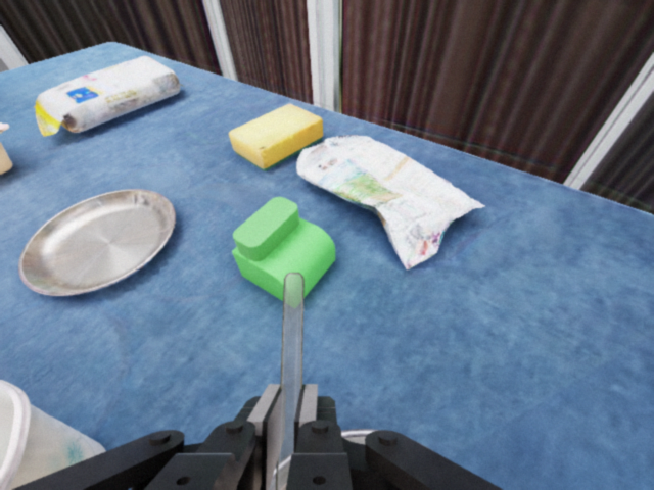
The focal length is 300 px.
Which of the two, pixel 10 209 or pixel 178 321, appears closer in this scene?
pixel 178 321

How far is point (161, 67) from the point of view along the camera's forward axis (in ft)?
1.622

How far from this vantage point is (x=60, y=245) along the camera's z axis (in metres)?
0.306

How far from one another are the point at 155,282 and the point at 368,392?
20.7 centimetres

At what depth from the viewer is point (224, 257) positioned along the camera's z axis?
29.1 cm

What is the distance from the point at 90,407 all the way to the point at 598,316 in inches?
15.11

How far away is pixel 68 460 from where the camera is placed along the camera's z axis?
15.2 centimetres

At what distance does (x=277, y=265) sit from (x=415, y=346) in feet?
0.402

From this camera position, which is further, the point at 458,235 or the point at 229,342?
the point at 458,235

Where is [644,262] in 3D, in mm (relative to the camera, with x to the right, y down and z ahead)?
(286, 16, 272)

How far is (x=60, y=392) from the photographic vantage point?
0.216 m

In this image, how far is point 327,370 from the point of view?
220mm

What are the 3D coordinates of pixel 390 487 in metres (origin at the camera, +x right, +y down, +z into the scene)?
(0.015, 0.059, 0.073)

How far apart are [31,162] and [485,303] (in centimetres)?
57.7

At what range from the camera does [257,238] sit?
0.767ft

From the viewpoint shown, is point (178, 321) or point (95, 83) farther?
point (95, 83)

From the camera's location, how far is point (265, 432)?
0.304 feet

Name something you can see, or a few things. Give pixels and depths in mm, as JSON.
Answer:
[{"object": "metal plate", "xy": [129, 241], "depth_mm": 308}, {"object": "green toy block", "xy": [273, 236], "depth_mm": 240}, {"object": "yellow sponge block", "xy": [267, 132], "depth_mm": 381}, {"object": "white crumpled bag", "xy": [407, 200], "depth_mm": 291}]
